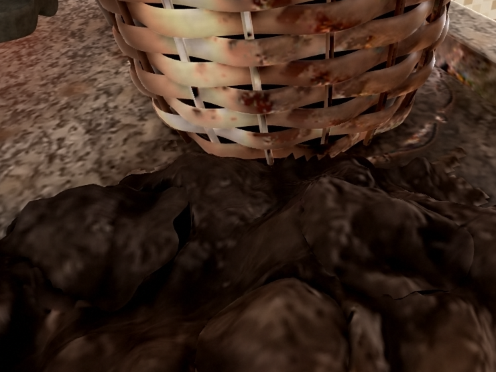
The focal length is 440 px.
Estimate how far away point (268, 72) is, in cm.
16.6
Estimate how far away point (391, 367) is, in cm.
9.2
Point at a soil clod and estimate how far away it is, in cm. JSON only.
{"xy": [375, 251], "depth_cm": 11.2}
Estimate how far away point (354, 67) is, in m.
0.166
